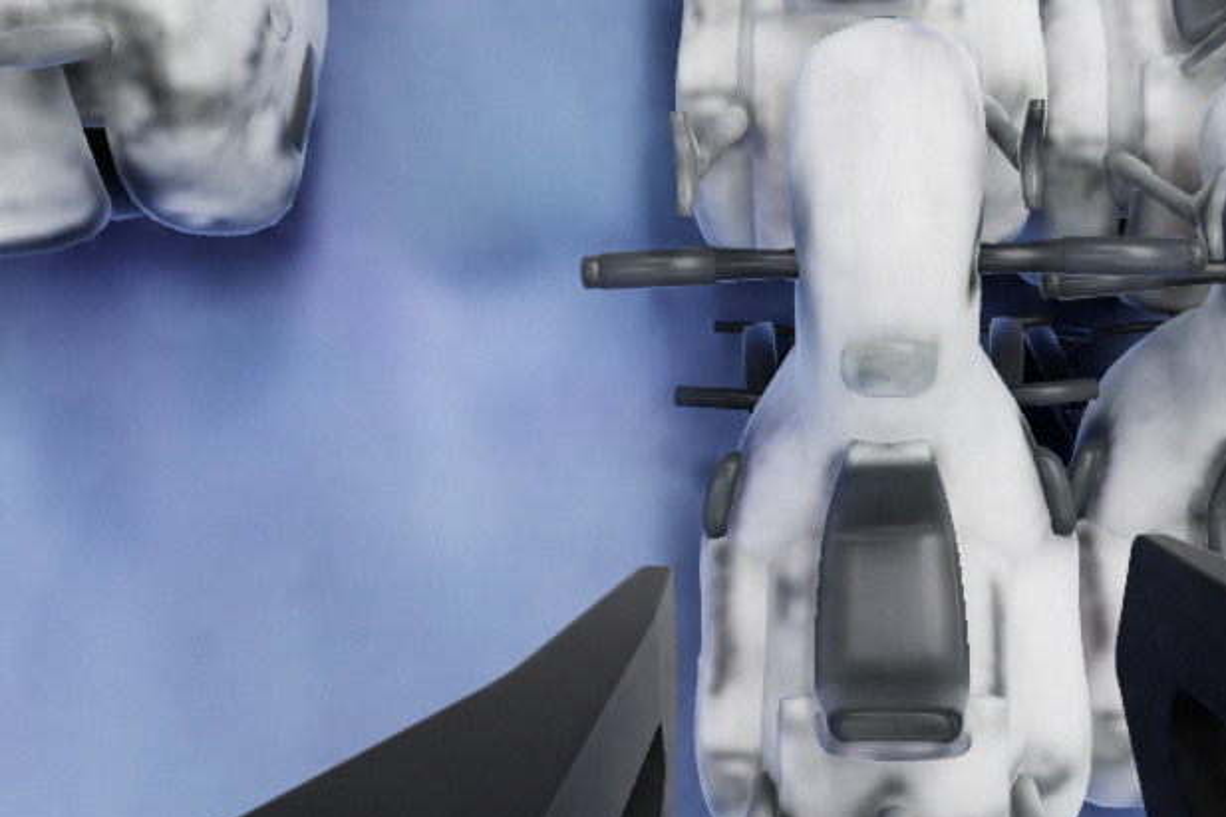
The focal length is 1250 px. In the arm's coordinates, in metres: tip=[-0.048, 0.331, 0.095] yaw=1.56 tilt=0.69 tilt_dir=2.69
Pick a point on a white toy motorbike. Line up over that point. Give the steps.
White toy motorbike: at (875, 656)
Where the gripper would land: (617, 606)
Offset right in the image ≈ 0.021 m
Offset up in the image ≈ -0.007 m
Image right, in the arm's axes = (cos(yaw), sin(yaw)) = (cos(1.56), sin(1.56)) = (0.011, 1.000)
Image up, in the arm's axes = (-sin(yaw), cos(yaw)) = (-1.000, 0.011)
Move = offset right × image right + offset up × image up = 0.021 × (0.011, 1.000) + (-0.007) × (-1.000, 0.011) = (0.007, 0.021) m
Target = tip + move = (-0.048, 0.331) + (0.007, 0.021) = (-0.041, 0.352) m
Length of the move = √(0.007² + 0.021²) = 0.022 m
Lined up before the move (within 0.02 m)? 0.022 ≥ 0.02, so no
